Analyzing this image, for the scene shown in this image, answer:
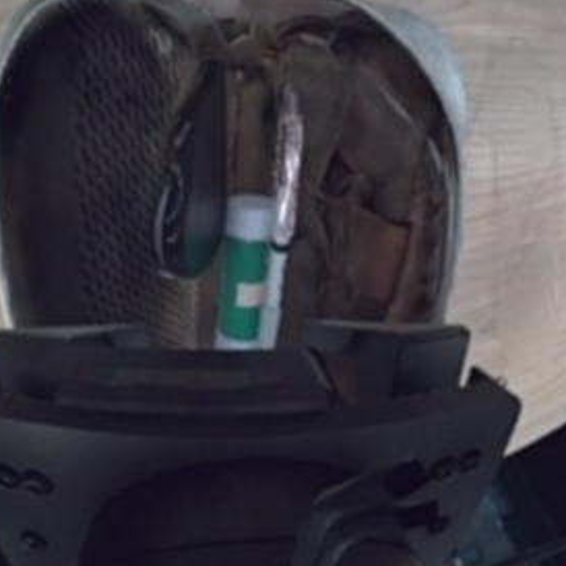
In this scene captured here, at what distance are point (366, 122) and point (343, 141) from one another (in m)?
0.01

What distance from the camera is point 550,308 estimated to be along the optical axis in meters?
0.29

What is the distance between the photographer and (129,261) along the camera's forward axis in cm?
12.5

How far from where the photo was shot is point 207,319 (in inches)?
8.12

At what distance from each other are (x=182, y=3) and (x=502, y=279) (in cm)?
26.4

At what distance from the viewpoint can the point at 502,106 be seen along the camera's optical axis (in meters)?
0.19

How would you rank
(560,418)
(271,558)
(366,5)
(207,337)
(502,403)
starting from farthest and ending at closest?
(560,418) → (207,337) → (366,5) → (502,403) → (271,558)

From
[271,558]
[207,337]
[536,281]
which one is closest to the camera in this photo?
[271,558]

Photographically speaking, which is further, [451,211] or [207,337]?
[207,337]

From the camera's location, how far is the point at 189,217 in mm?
134

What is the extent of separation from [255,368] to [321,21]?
0.12 metres

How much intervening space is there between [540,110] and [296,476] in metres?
0.26

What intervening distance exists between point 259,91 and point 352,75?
5.5cm

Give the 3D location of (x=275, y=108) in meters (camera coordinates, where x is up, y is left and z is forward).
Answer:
(0.077, 0.001, 0.158)

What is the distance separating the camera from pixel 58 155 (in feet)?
0.27

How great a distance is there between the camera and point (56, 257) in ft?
0.31

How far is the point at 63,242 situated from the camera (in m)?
0.10

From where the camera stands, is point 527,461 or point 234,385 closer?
point 234,385

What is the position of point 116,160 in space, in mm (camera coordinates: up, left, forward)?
(37, 50, 103)

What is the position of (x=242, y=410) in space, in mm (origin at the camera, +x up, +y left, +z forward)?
(-19, 6, 56)

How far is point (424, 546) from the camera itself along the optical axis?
7.0cm

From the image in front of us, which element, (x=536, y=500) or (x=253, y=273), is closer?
(x=253, y=273)

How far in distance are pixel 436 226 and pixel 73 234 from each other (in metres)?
0.10
